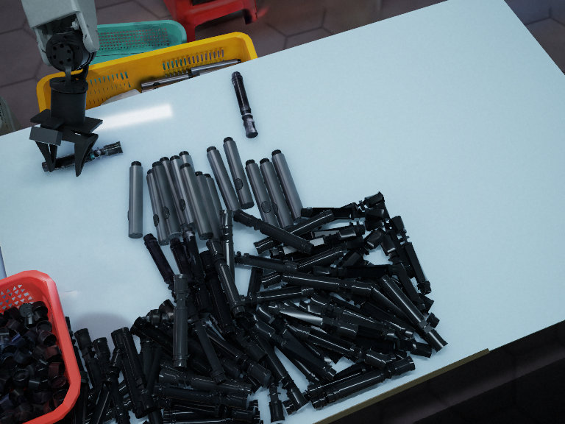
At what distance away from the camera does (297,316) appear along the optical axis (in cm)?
102.6

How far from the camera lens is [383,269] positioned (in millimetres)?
1092

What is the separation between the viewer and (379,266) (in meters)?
1.09

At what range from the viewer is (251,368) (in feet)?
3.23

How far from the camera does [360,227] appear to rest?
3.686ft

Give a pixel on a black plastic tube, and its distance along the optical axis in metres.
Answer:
(253, 372), 0.982 metres

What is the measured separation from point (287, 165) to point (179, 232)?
24.2 cm

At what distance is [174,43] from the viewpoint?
216.0 centimetres

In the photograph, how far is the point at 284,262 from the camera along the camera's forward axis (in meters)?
1.08

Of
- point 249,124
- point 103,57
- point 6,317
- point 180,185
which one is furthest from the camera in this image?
point 103,57

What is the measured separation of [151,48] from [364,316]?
146.7 cm

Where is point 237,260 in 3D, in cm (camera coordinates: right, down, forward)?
(-7.9, 8.5, 109.1)

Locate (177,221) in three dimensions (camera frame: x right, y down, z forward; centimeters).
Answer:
(-18.7, 1.8, 111.5)

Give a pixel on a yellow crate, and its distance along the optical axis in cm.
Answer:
(139, 65), 177.5 cm

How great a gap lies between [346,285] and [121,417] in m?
0.42

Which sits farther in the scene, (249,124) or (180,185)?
(249,124)

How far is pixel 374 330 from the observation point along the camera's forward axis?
1.02m

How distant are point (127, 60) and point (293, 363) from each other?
1.09m

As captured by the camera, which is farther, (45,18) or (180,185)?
(180,185)
